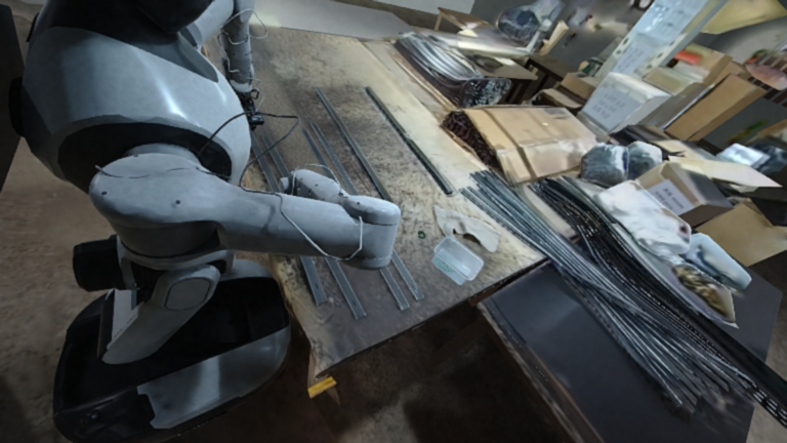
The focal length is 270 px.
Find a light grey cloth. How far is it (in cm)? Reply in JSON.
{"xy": [462, 222], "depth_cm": 116.9}
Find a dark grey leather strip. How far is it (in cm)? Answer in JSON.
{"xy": [312, 271], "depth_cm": 83.1}
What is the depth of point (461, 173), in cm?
145.9
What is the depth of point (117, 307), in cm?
81.8
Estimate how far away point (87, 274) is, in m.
0.617
